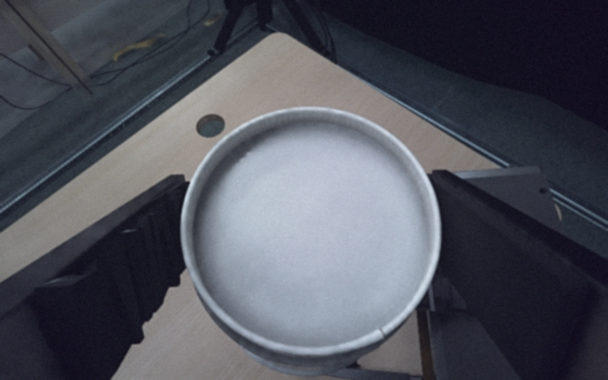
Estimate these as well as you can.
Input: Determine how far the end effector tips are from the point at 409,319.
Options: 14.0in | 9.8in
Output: 14.0in
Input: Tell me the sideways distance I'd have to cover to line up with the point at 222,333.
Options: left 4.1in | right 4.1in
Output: left 4.1in
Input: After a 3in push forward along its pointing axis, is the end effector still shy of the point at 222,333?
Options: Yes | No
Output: Yes
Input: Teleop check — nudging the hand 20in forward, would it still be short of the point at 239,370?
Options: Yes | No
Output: No
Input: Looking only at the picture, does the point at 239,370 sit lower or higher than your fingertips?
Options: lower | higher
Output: lower
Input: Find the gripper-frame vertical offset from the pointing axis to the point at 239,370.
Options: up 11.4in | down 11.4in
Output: down 11.4in
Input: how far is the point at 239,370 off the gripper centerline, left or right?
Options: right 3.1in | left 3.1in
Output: left 3.1in
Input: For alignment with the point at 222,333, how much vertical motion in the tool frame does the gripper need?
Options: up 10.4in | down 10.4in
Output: down 10.4in
